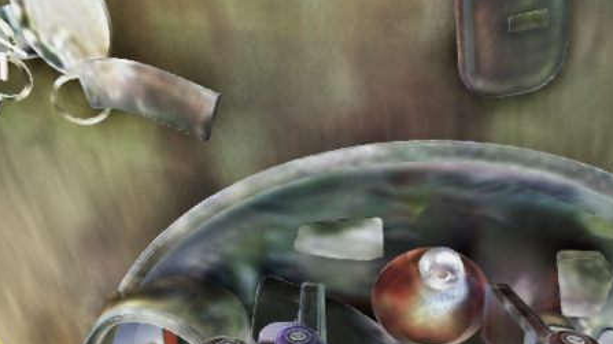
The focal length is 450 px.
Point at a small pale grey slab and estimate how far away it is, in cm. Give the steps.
Position in the image: (354, 243)
Edges: (296, 238), (382, 238)
Size in pixels = 382 - 296 = 86 px
Physical size: about 3.5 cm
Distance = focal length * physical size / size in pixels = 450 * 3.5 / 86 = 18.3 cm
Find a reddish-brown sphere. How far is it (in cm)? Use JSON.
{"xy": [431, 281], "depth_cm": 16.2}
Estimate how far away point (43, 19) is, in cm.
16.4
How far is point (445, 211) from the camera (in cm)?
17.5
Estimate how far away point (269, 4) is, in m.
0.167
